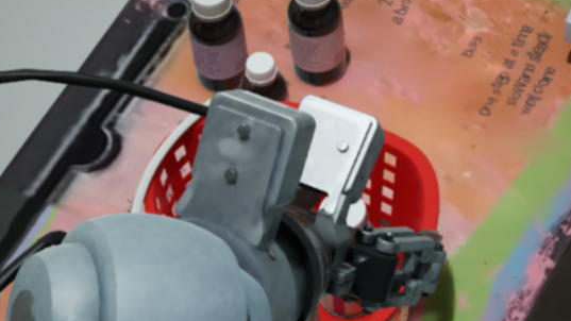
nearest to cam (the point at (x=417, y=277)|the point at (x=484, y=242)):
point at (x=417, y=277)
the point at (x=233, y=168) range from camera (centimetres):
67
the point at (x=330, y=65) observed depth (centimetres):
123
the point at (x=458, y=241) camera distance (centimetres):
116
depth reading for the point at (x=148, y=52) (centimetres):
128
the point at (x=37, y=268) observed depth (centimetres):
61
